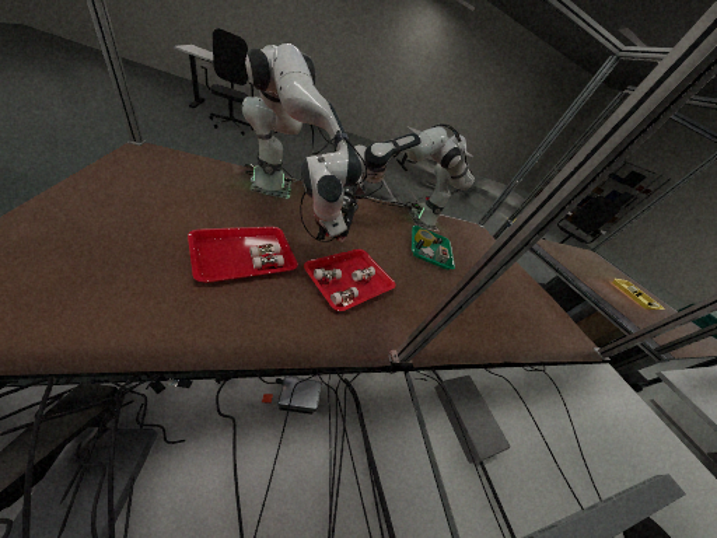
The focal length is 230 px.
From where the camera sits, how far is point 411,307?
37.64 inches

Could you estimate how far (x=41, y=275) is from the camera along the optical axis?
592 mm

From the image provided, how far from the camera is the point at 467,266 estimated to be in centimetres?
136.2

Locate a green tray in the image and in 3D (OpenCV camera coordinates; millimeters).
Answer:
(450, 261), at (529, -44, 1301)

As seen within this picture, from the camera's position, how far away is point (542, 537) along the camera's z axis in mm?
518

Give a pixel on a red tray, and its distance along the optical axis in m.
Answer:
(237, 261), 0.830 m

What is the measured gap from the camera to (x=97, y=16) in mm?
863

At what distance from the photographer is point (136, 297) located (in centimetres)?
62.9

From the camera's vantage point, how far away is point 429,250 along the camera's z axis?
1281 millimetres

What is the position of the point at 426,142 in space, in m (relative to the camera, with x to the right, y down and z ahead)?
(0.293, -0.547, 0.973)

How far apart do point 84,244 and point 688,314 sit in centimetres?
222.1

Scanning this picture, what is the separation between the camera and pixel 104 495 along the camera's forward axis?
37.0 cm

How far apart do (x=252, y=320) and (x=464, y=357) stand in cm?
76.5

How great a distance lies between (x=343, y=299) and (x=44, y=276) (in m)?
0.81

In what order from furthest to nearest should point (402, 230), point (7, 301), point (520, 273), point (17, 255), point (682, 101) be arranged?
1. point (520, 273)
2. point (402, 230)
3. point (17, 255)
4. point (7, 301)
5. point (682, 101)

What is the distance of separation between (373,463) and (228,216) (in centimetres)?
102.5

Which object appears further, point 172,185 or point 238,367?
point 172,185

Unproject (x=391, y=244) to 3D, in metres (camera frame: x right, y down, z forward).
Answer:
(0.185, -0.137, 1.264)

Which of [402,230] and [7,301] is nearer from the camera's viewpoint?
[7,301]
